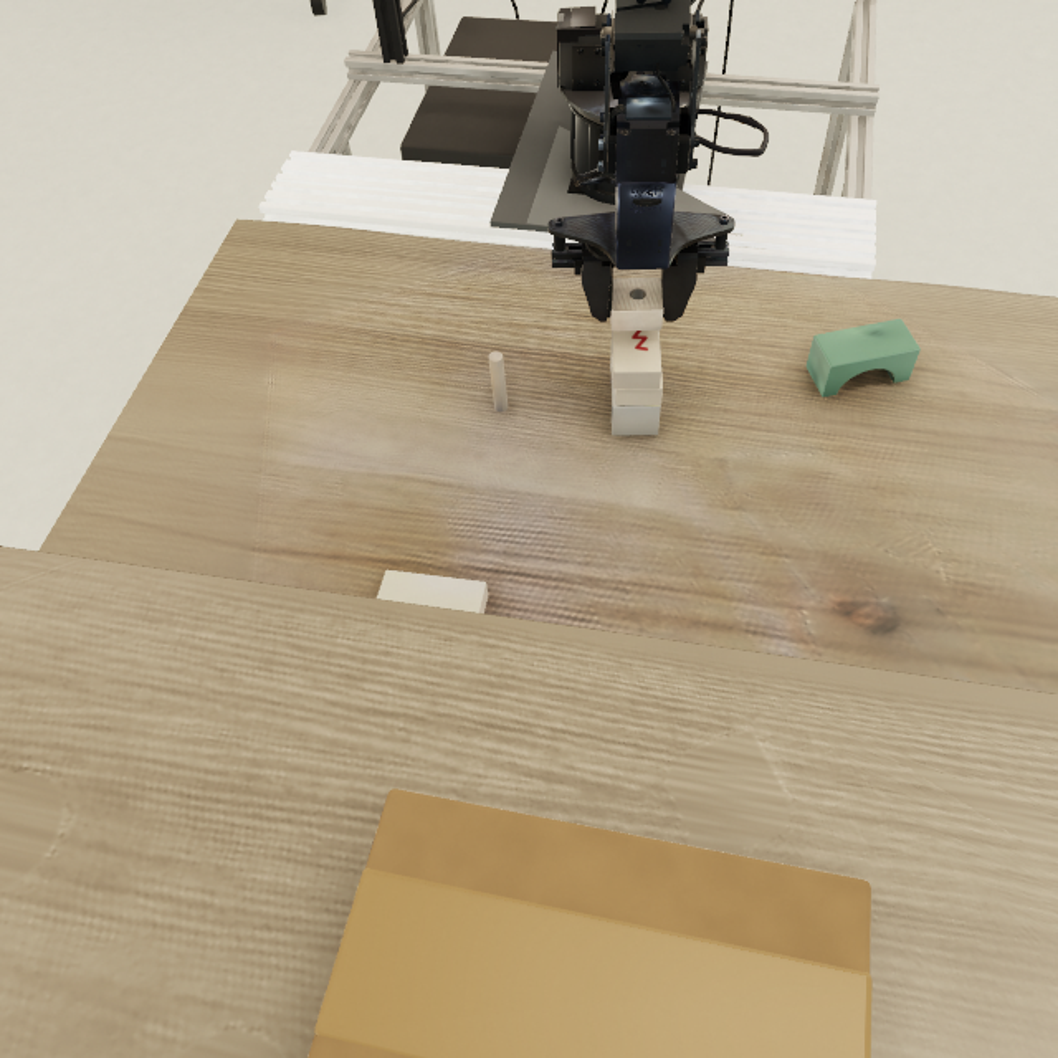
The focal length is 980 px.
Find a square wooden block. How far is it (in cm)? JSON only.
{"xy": [640, 301], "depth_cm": 58.6}
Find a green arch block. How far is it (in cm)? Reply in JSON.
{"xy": [858, 346], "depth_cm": 63.6}
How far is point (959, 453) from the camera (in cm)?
61.9
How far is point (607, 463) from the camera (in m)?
0.63
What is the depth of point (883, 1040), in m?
0.32
